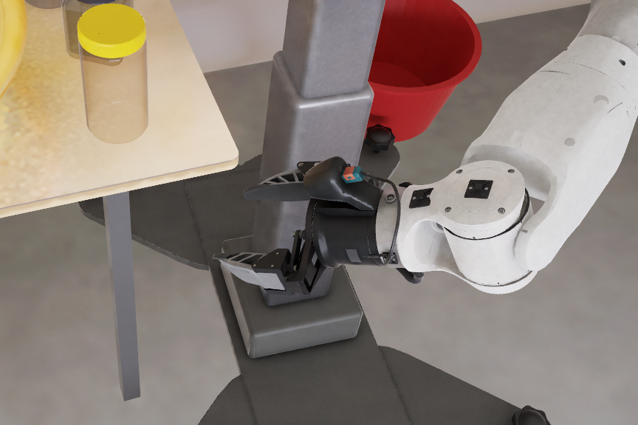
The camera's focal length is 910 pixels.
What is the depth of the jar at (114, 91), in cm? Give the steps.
Real span ≈ 7.2 cm
Opposite edges: (83, 92), (147, 90)
Span in the image = sqrt((147 - 83)^2 + (92 - 90)^2) = 64 px
Depth = focal length * real span / span in the image = 910 * 7.2 / 64 = 102.4 cm
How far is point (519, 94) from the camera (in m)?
0.800
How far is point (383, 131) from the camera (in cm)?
193.4
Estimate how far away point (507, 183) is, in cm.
74.2
